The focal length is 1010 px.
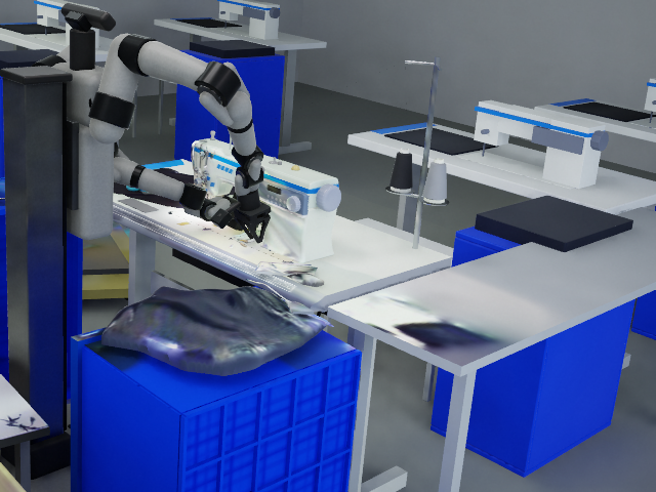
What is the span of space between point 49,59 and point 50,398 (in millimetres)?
856

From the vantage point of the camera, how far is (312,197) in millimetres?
2623

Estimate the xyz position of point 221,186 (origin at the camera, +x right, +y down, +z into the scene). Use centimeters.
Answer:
(-30.5, -17.2, 290.9)

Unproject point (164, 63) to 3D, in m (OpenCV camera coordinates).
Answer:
(-0.364, -0.407, 2.251)

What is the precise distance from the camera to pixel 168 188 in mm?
2741

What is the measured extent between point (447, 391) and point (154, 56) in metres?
1.598

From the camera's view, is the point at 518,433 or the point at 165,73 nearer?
the point at 165,73

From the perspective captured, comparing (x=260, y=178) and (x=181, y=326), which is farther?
(x=260, y=178)

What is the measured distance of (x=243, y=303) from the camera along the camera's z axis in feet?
7.856

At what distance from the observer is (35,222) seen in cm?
240.3

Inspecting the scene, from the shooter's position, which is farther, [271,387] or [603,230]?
[603,230]

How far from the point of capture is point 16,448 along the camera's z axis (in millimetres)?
2345

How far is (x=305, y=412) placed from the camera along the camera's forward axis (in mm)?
2270

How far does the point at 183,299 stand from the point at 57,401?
0.516 meters

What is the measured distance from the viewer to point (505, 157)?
13.216ft

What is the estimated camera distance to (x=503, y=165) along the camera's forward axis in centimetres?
388.6

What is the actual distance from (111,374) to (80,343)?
0.370 ft
